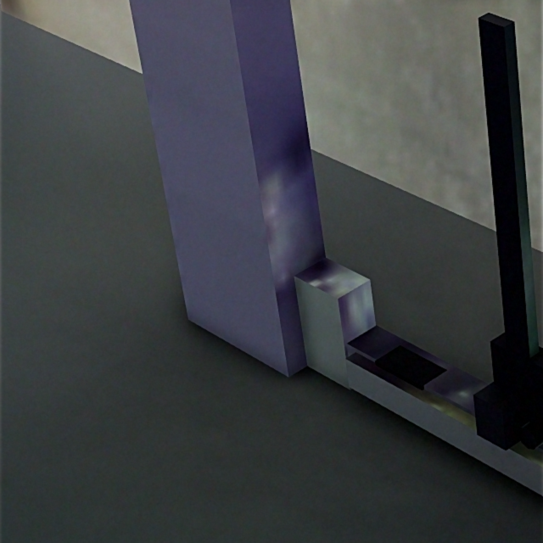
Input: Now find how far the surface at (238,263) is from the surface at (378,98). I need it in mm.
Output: 135
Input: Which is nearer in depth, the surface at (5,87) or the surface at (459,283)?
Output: surface at (459,283)
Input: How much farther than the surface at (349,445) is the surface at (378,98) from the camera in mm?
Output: 132
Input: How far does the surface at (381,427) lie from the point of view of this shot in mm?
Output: 736
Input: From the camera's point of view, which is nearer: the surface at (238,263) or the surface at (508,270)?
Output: surface at (508,270)
